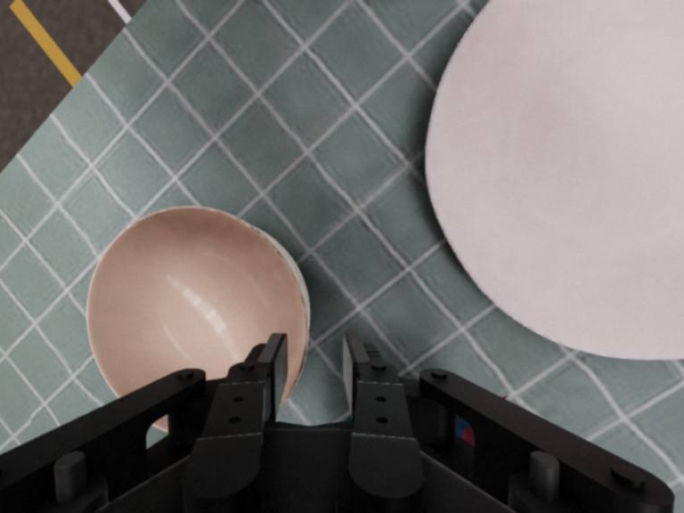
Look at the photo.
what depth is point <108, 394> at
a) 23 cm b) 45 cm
a) 23 cm
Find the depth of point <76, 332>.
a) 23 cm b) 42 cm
a) 23 cm
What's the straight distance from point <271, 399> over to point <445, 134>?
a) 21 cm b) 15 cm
b) 15 cm
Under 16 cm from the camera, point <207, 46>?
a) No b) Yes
a) No
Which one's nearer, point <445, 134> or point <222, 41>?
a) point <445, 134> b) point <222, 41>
a) point <445, 134>
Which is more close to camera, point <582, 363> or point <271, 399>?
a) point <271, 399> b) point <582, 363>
a) point <271, 399>
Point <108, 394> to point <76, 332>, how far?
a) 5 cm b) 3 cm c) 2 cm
a) 5 cm
